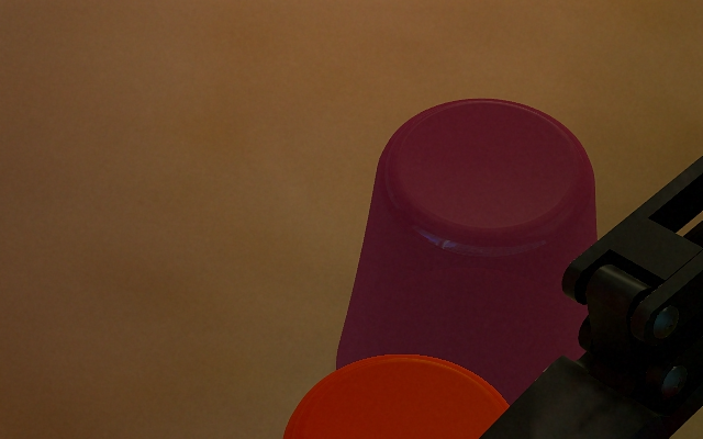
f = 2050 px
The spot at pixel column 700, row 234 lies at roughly 0.273 metres from the camera.
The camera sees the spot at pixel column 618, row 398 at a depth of 0.264 metres.
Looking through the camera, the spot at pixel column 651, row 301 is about 0.254 metres away.
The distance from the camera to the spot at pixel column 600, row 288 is 0.259 metres.
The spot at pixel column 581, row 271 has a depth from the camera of 0.262 metres.
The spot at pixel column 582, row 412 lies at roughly 0.264 metres from the camera.
